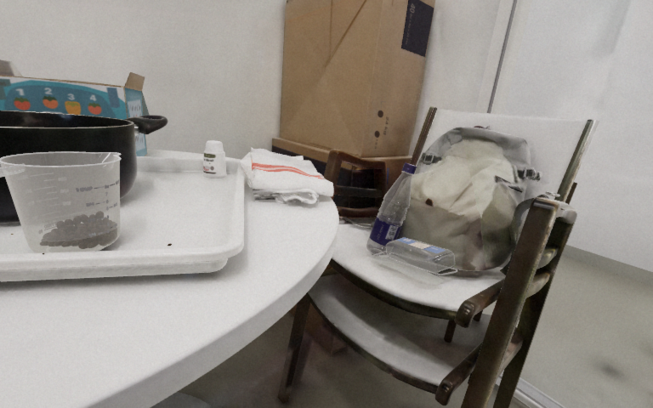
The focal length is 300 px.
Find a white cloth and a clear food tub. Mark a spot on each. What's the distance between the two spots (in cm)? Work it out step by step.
White cloth: at (311, 200), depth: about 49.5 cm
Clear food tub: at (401, 259), depth: about 66.4 cm
Gap across the image: about 22.7 cm
Depth gap = 66.4 - 49.5 = 16.9 cm
Straight-line distance = sqrt(gap across the image^2 + depth gap^2) = sqrt(22.7^2 + 16.9^2) = 28.3 cm
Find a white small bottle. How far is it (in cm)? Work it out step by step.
Position in the image: (210, 171)
Edges: (214, 141), (214, 178)
Apparent size = 178 - 141 = 37 px
Real size: about 7.2 cm
Depth = focal length * real size / apparent size = 300 * 7.2 / 37 = 58.4 cm
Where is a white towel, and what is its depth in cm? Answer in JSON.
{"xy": [273, 173], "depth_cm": 50.2}
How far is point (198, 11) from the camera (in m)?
1.068
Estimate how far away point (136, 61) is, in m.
1.001
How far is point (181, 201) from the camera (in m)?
0.452
